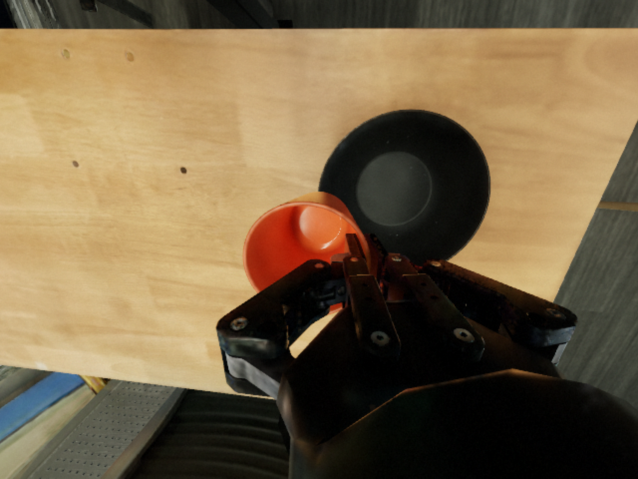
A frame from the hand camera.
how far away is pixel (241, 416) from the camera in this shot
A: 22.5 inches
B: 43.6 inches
A: 22.5 inches
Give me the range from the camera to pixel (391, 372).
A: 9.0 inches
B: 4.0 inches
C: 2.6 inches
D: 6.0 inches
C: 2.6 inches
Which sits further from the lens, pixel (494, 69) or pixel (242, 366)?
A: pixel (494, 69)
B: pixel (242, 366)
A: pixel (494, 69)
